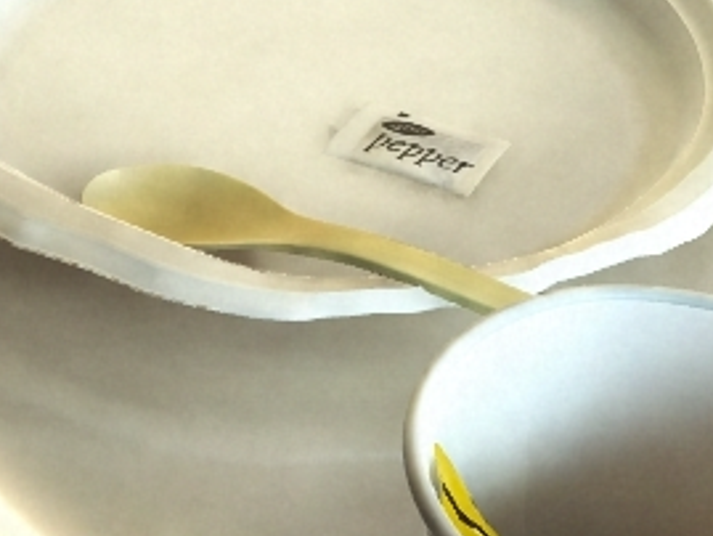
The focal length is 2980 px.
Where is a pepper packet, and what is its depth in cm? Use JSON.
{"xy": [393, 149], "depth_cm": 70.4}
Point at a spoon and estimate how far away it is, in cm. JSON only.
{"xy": [221, 218], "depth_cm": 66.7}
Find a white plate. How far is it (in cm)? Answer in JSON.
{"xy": [231, 62], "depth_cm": 73.7}
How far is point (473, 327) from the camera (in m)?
0.46
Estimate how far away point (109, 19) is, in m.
0.75
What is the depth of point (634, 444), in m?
0.48
